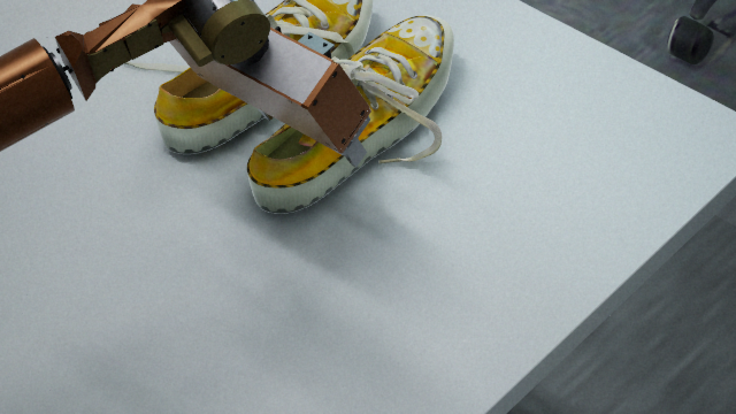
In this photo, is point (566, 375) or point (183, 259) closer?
point (183, 259)

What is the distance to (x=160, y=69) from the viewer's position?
209.4 centimetres

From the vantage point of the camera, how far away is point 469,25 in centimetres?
212.3

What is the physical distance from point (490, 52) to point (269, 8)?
21.0 centimetres

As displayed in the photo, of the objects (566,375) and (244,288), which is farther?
(566,375)

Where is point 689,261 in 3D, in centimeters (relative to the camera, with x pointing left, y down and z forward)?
(-40.4, 6.9, 296.2)

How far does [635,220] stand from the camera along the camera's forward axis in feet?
6.373

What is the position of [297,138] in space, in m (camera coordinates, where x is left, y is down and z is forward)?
(0.060, -0.058, 2.000)

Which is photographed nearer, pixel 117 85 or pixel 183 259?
pixel 183 259

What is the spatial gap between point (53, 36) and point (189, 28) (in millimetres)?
484

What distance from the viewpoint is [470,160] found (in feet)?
6.562

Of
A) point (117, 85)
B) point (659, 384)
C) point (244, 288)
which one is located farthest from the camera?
point (659, 384)

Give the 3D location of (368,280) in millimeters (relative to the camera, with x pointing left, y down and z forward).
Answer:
(0, 59, 1906)

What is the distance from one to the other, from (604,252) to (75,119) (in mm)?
482

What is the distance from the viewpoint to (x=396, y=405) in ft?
5.944

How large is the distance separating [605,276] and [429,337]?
155 millimetres

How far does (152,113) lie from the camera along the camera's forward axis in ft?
6.748

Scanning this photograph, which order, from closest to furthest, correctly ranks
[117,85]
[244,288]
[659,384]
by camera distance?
[244,288] < [117,85] < [659,384]

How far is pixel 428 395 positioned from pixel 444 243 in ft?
0.535

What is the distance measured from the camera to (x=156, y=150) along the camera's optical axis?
6.639 feet

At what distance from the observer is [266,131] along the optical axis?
2.035 m

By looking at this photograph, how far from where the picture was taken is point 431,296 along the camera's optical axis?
1.891 m

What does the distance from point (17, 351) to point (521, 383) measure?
0.399 metres
